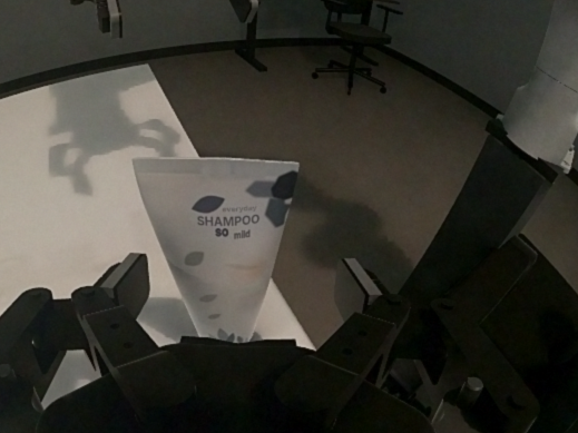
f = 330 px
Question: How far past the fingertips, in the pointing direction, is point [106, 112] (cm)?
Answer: Roughly 33.6 cm

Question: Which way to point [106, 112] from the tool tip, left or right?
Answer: Left

